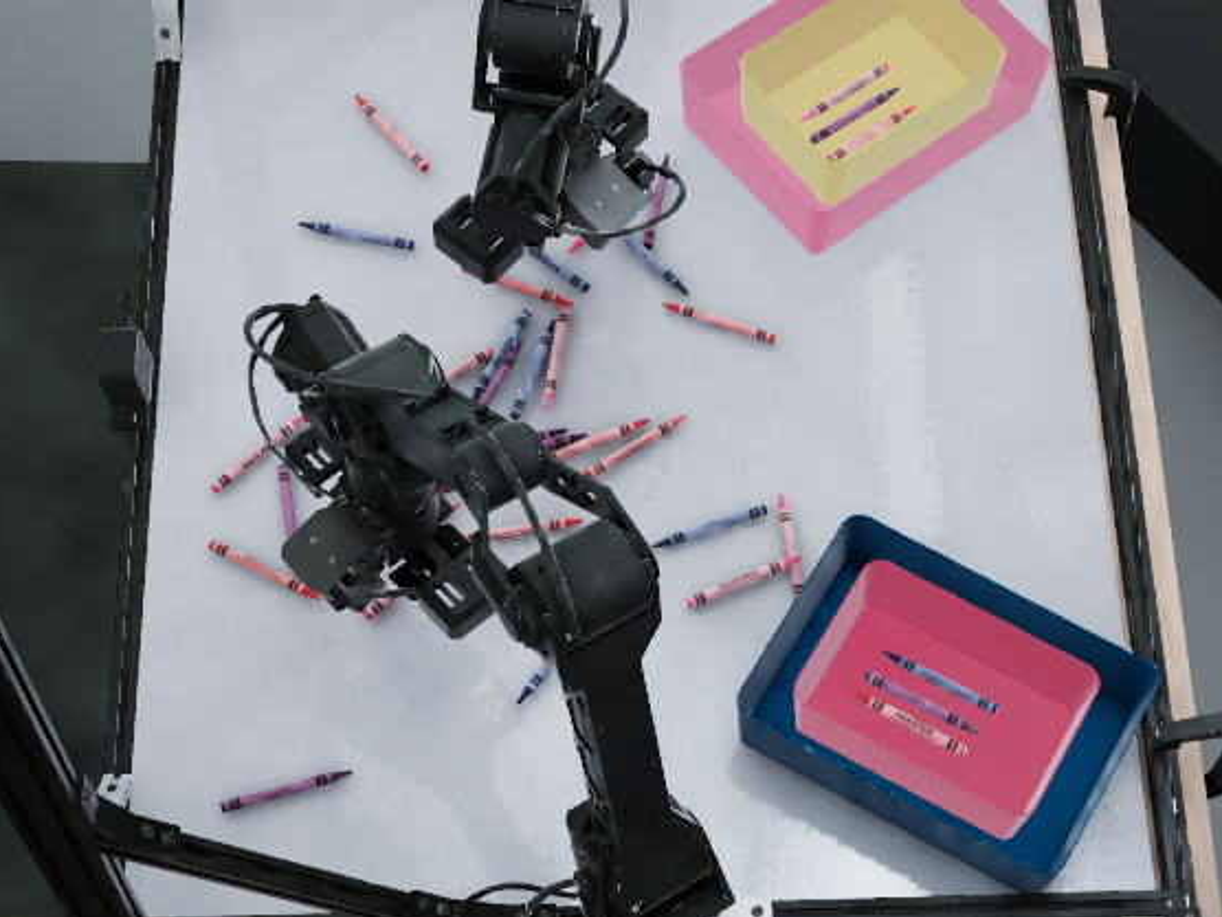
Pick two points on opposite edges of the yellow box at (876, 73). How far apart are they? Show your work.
Real size ≈ 19.9 cm
Endpoints: (767, 144), (969, 13)
Apparent size = √((969 - 767)² + (144 - 13)²) = 241 px
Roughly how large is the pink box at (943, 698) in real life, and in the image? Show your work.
Real size ≈ 19.4 cm
Endpoints: (824, 634), (1061, 761)
Apparent size = √((1061 - 824)² + (761 - 634)²) = 269 px
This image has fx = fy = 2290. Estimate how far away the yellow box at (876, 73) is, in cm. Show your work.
Depth = focal length · real size / apparent size = 2290 · 19.9 / 241 = 189.1 cm
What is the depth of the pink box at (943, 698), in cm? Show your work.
Depth = focal length · real size / apparent size = 2290 · 19.4 / 269 = 165.2 cm
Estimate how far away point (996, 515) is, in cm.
175.9
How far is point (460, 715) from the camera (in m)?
1.655
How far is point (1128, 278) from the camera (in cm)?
186.4
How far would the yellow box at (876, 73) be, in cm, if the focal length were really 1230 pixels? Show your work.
Depth = focal length · real size / apparent size = 1230 · 19.9 / 241 = 101.6 cm
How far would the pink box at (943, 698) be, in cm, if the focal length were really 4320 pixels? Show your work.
Depth = focal length · real size / apparent size = 4320 · 19.4 / 269 = 311.6 cm
